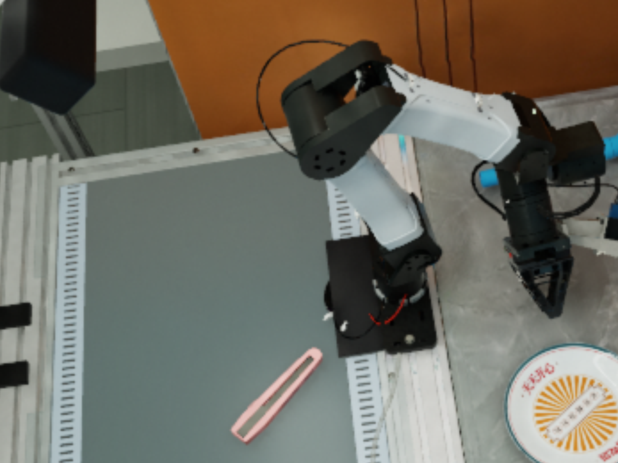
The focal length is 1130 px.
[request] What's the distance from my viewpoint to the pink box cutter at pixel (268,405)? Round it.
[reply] approximately 1.4 m
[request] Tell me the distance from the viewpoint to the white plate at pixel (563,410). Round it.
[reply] approximately 1.4 m
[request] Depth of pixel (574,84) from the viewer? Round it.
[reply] approximately 1.7 m
